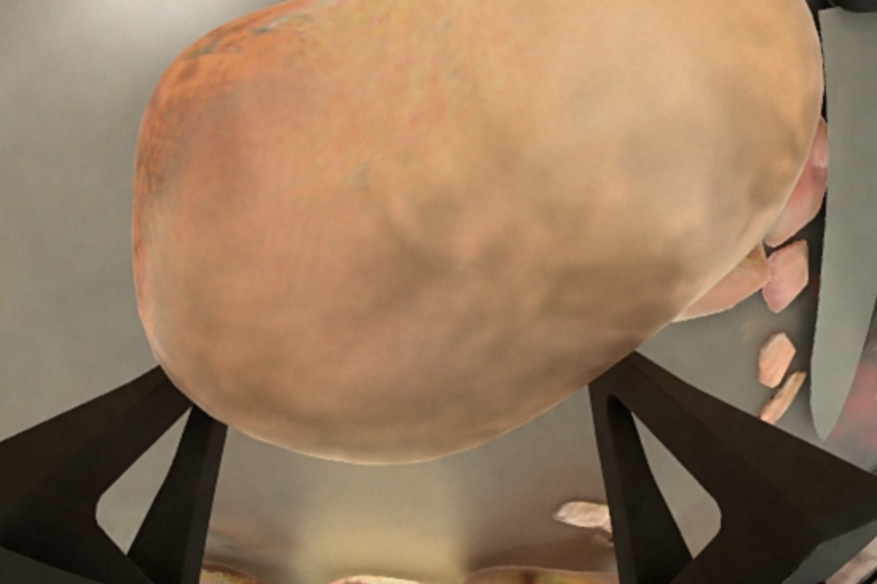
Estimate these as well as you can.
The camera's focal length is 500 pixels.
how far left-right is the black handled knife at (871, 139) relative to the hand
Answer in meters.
Right 0.180 meters.
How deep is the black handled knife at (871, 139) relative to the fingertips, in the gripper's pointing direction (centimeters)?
5.1 centimeters.
